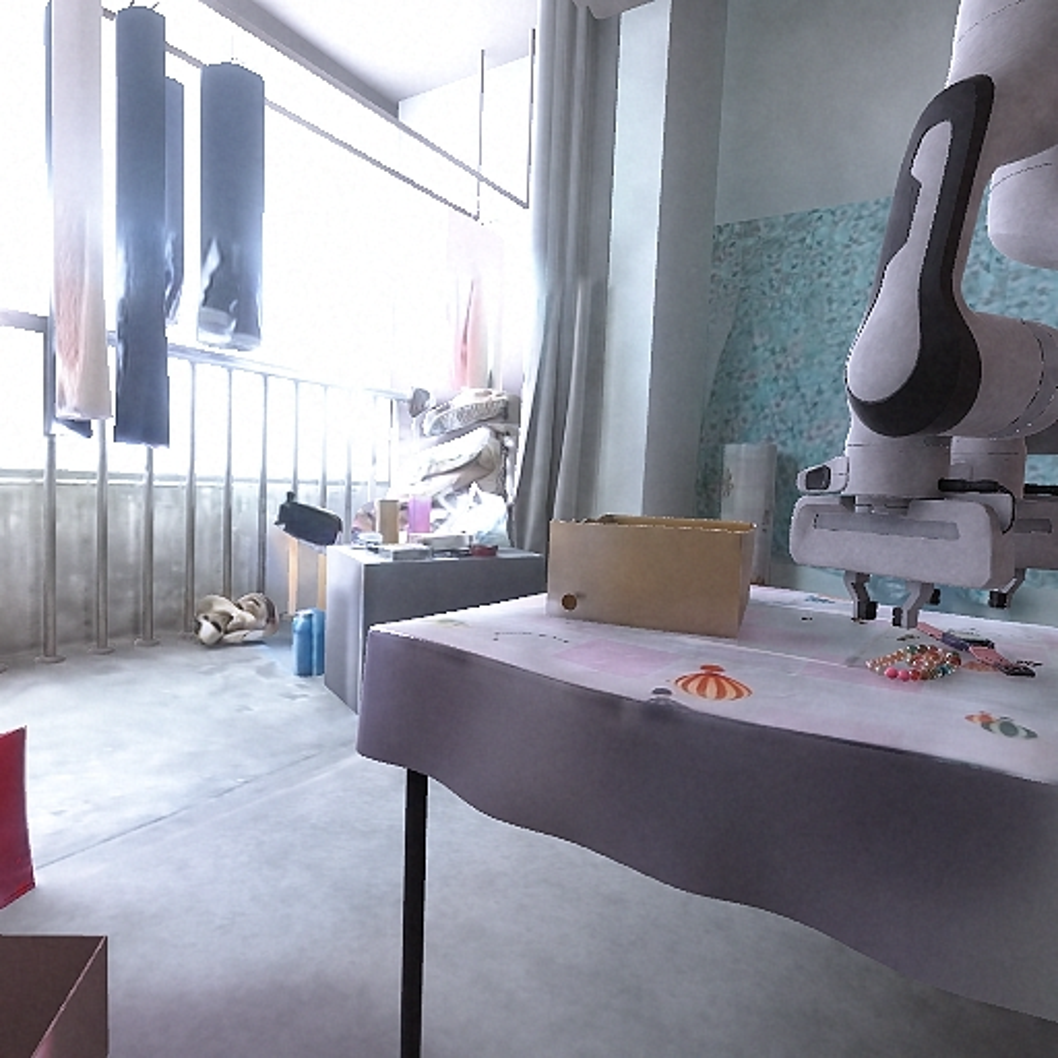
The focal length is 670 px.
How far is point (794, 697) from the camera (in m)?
0.548
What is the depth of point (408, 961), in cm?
73.5
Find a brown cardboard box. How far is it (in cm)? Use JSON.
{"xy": [592, 561], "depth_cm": 81.0}
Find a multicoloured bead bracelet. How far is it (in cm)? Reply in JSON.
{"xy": [873, 664], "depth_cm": 62.4}
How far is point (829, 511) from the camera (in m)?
0.670
